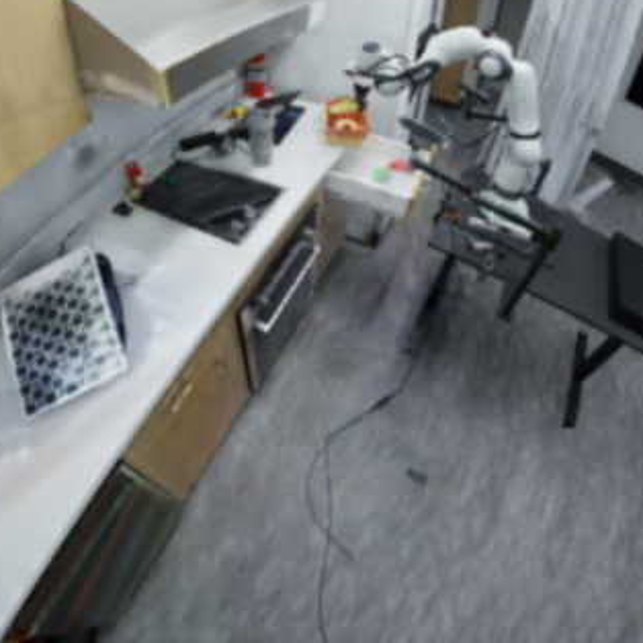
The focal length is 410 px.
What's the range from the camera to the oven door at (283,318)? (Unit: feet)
5.5
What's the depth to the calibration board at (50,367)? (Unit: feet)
2.8
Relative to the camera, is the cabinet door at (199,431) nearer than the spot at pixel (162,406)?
no
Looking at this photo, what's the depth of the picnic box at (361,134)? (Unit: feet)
4.8
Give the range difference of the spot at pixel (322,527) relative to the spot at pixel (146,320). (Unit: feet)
1.8
